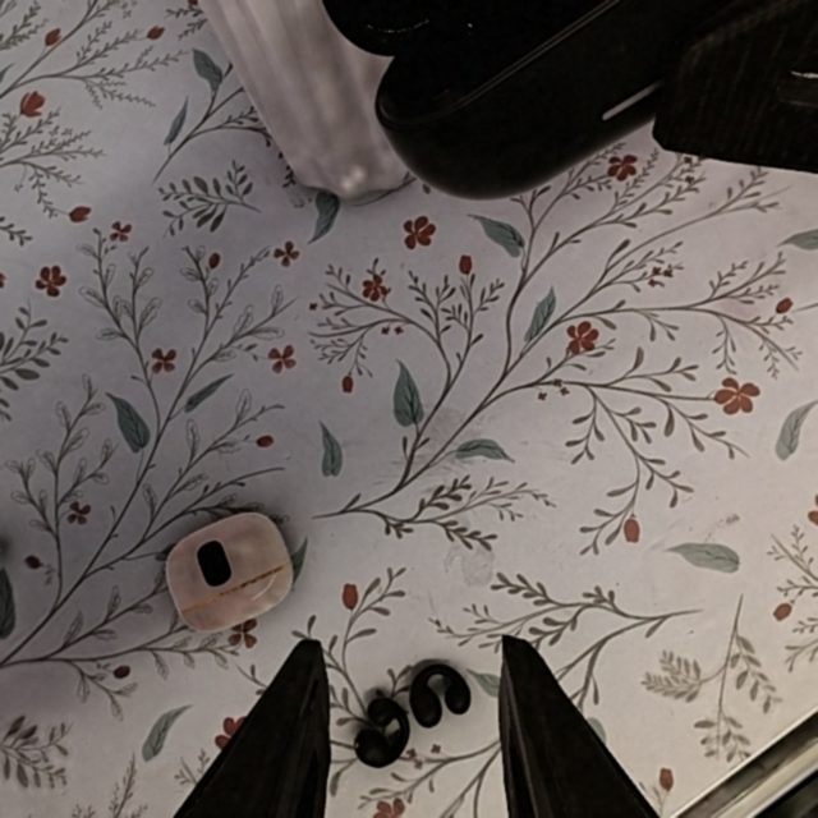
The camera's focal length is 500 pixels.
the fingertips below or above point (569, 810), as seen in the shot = above
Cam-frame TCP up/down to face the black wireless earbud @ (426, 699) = down
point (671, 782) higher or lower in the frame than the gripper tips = lower
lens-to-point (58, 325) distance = 0.27 m
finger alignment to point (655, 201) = right: 0.12 m, up: 0.06 m
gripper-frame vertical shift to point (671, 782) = down: 0.15 m
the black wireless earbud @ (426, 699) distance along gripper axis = 0.07 m
